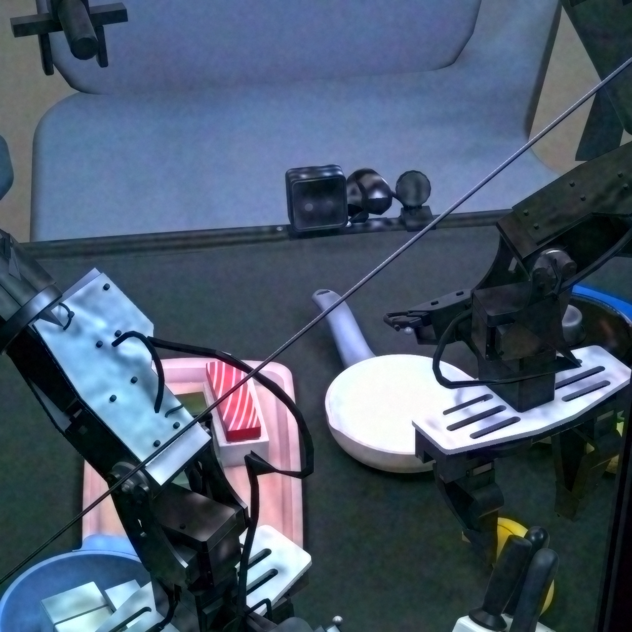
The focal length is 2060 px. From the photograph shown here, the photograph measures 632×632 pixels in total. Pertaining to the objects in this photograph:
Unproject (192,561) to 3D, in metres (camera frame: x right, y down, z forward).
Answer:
(-0.065, 0.129, 1.079)

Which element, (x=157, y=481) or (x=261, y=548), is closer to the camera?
(x=157, y=481)

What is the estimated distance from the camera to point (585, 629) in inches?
53.44

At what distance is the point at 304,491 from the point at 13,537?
8.14 inches

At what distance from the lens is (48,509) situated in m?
1.435

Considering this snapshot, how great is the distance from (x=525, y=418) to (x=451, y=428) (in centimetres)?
4.7

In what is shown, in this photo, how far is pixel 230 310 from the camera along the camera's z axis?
161.4 centimetres

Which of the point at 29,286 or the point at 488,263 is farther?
the point at 488,263

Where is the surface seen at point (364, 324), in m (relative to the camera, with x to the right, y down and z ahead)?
(0.038, 0.007, 1.604)

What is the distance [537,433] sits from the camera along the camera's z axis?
1283mm

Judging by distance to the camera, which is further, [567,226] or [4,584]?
[4,584]

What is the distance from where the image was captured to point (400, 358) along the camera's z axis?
1528 millimetres

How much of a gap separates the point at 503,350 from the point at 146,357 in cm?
26.2

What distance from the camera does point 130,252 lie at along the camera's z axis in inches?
65.84

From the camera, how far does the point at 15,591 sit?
1.304m

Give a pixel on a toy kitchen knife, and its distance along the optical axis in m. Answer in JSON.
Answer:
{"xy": [521, 622], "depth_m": 1.169}

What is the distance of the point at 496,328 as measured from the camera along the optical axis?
124.9 centimetres

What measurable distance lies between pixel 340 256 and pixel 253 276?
0.076 meters
